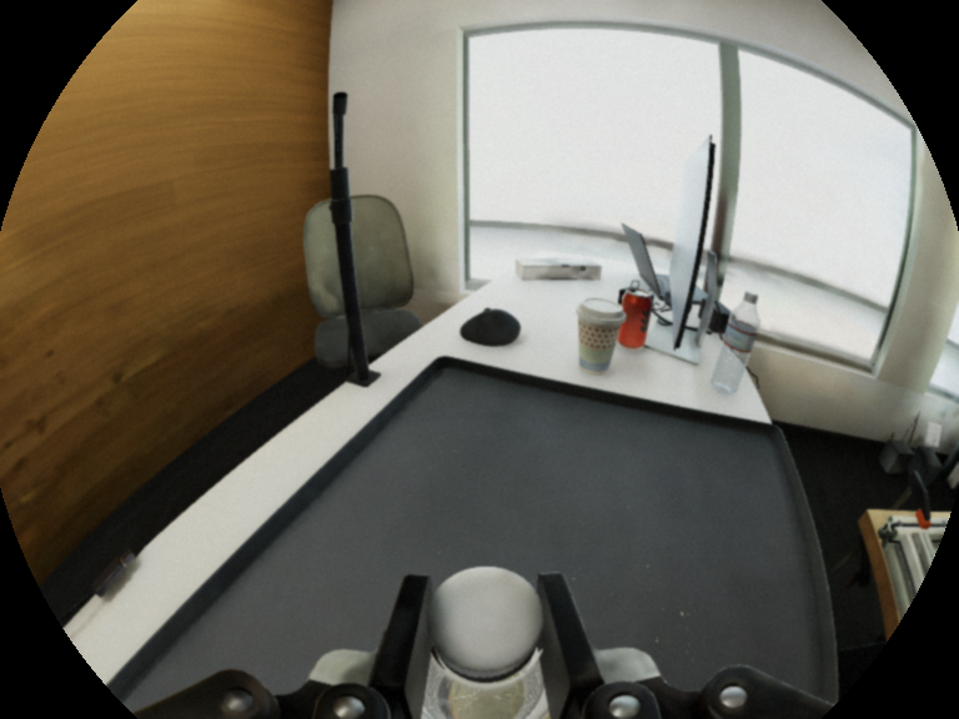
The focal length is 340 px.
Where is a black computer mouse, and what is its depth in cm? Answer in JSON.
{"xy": [485, 327], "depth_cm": 69.3}
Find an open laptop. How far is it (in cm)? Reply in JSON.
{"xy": [662, 286], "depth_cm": 110.1}
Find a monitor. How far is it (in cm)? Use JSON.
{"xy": [663, 343], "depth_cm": 70.3}
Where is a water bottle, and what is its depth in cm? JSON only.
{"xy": [744, 313], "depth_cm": 45.9}
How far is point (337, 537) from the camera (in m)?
0.31
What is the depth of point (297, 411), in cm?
167.5
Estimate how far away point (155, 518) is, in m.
0.91
